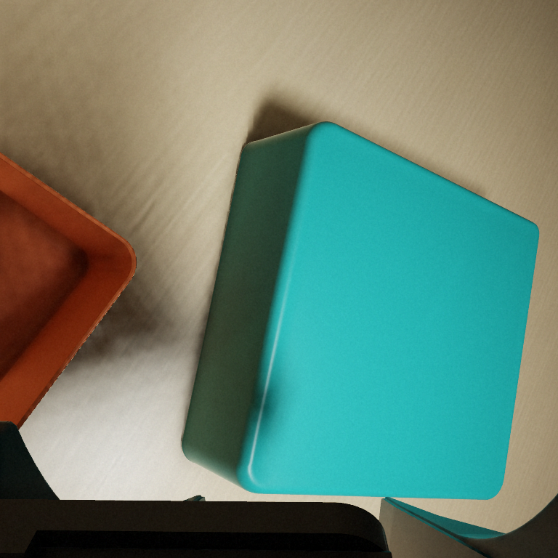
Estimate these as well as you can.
Pointing the fingers straight at the teal bin at pixel (331,264) calls for a shift of two centimetres to the right and five centimetres up.
The vertical component of the spot at pixel (250,179)'s offset from the gripper axis, in the wrist image, is eight centimetres up.
Centering the tool tip on the spot at pixel (250,179) calls for a sideways translation of two centimetres to the left.
With the gripper as reference, the spot at pixel (524,129) sits to the right.
To be level with the teal bin at pixel (331,264), the gripper must still advance ten centimetres.
